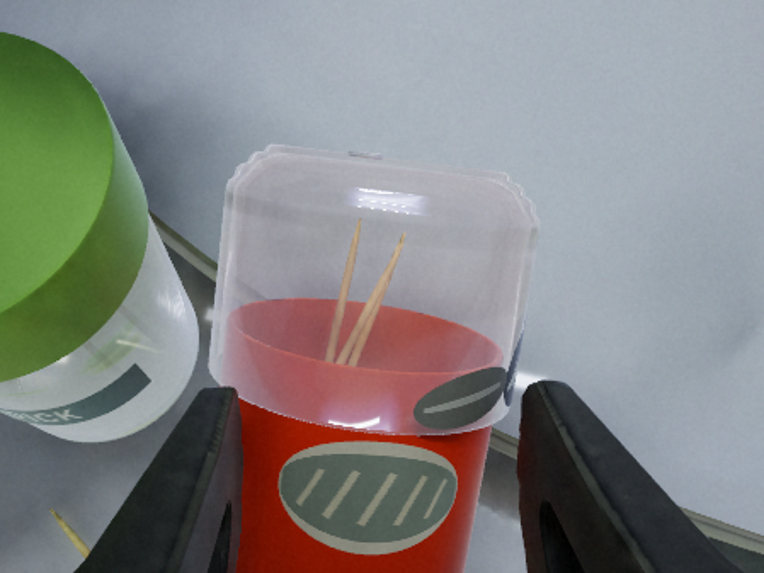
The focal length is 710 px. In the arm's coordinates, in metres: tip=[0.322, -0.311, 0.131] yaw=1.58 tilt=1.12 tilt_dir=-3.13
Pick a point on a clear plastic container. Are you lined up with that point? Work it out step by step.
Clear plastic container: at (364, 240)
Going straight down, the gripper lands at: (365, 457)
Offset right in the image: about -0.003 m
Offset up in the image: about 0.018 m
Image right, in the arm's axes = (cos(yaw), sin(yaw)) = (cos(1.58), sin(1.58)) = (-0.009, 1.000)
Image up, in the arm's axes = (-sin(yaw), cos(yaw)) = (-1.000, -0.009)
Move = offset right * image right + offset up * image up = -0.003 * (-0.009, 1.000) + 0.018 * (-1.000, -0.009) = (-0.018, -0.003) m
Target = tip + move = (0.322, -0.311) + (-0.018, -0.003) = (0.304, -0.314) m
Length of the move = sqrt((-0.018)^2 + (-0.003)^2) = 0.018 m
Lined up (within 0.02 m)? 0.018 < 0.02, so yes
